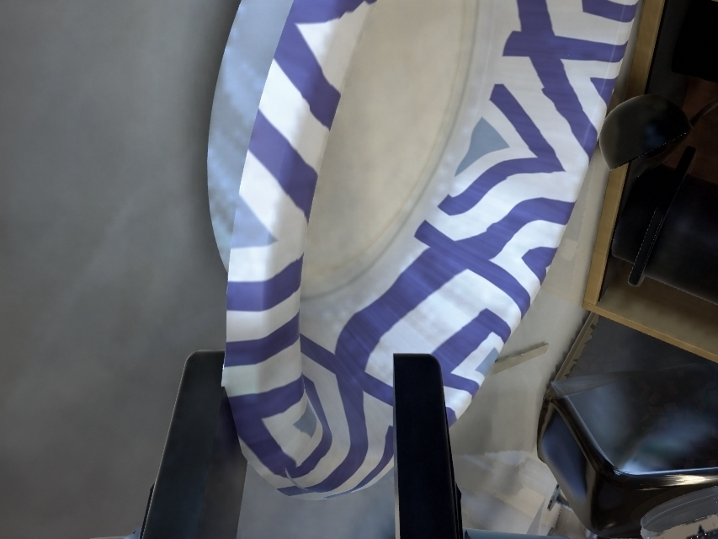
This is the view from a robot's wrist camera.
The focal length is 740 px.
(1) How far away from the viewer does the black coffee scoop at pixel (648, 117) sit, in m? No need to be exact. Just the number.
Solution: 0.33
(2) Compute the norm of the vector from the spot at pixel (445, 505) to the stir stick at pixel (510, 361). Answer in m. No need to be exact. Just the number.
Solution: 0.30
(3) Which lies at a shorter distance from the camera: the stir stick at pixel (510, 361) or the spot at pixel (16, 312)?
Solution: spot at pixel (16, 312)
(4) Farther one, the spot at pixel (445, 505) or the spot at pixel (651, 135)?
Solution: spot at pixel (651, 135)
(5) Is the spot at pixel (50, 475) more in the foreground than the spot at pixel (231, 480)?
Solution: No
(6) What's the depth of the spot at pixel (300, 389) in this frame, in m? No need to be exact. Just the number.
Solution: 0.10
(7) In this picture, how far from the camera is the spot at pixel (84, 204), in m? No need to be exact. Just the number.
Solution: 0.11
